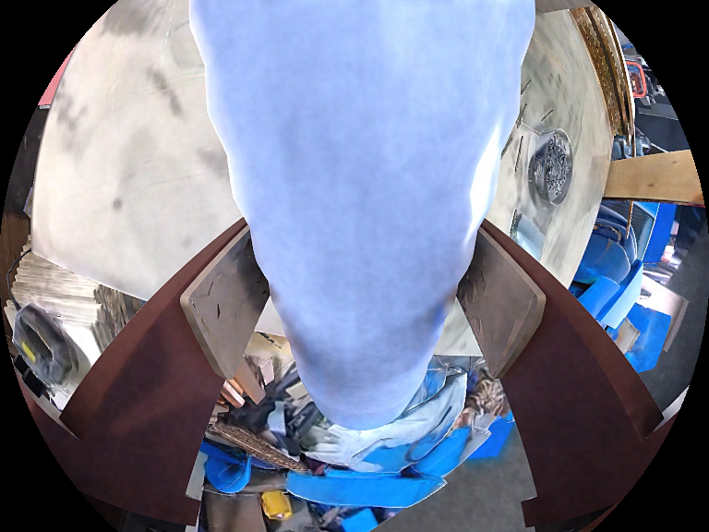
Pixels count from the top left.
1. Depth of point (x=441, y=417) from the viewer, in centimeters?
107.3
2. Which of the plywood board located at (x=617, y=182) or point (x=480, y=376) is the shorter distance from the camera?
plywood board located at (x=617, y=182)
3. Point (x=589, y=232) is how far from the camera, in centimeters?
45.6
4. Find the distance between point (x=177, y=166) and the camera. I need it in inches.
5.2
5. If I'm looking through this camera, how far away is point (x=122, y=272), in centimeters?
13.9
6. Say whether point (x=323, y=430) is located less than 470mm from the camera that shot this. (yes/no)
no
